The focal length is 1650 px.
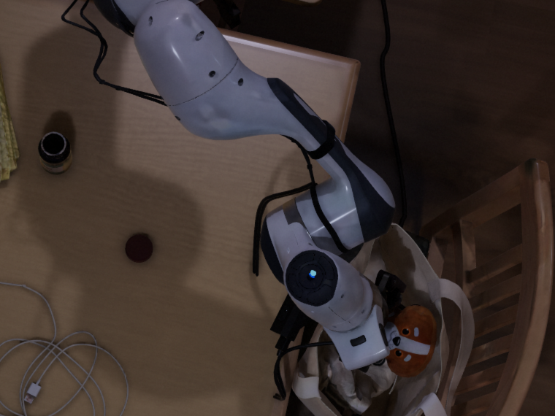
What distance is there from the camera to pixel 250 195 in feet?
8.075

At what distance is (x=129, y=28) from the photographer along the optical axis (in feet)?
6.965

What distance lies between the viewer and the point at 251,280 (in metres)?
2.429

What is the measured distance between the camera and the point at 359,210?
2.141 m

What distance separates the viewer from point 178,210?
2446 millimetres

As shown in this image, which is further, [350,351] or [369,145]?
[369,145]

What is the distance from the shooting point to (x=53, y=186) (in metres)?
2.439

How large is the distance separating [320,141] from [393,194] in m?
1.177

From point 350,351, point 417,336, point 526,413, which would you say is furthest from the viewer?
point 526,413

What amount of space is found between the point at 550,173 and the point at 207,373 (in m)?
1.172

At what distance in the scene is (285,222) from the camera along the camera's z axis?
216.6cm

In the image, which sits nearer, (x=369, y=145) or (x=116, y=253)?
(x=116, y=253)

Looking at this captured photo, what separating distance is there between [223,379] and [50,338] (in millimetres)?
257

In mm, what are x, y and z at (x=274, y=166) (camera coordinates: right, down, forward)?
(-4, -62, 2475)

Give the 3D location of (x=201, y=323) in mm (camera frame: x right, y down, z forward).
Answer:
(-111, 169, 2407)

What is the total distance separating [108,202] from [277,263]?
1.238ft

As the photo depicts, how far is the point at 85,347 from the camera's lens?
2.385 meters
